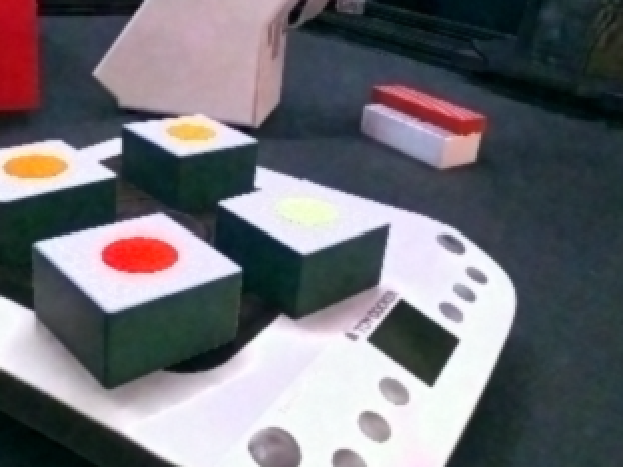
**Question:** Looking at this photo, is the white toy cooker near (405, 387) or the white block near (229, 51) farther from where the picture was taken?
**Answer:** The white block lies farther out.

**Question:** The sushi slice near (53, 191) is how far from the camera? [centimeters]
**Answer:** Close to 19.7 centimetres.

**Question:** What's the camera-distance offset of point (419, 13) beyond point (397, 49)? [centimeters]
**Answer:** The gap is 21.9 centimetres.

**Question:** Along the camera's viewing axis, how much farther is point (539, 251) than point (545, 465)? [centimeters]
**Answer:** 13.1 centimetres behind.

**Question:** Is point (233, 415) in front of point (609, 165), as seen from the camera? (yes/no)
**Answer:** Yes.

